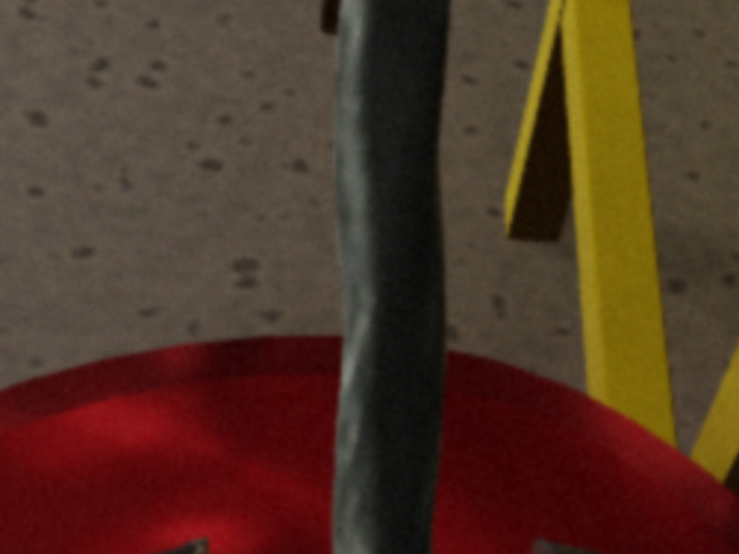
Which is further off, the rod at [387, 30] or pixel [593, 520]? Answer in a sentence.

Seen from the camera, of the rod at [387, 30] and pixel [593, 520] the further one is pixel [593, 520].

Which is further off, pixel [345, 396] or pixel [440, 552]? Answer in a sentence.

Seen from the camera, of pixel [345, 396] and pixel [440, 552] the further one is pixel [440, 552].

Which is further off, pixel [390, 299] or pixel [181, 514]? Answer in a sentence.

Seen from the camera, of pixel [390, 299] and pixel [181, 514] the further one is pixel [181, 514].

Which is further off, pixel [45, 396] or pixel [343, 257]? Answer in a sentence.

Seen from the camera, of pixel [45, 396] and pixel [343, 257] the further one is pixel [45, 396].

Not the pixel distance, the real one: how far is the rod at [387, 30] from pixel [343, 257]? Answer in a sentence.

distance from the rod at [387, 30] to pixel [343, 257] is roughly 29 mm

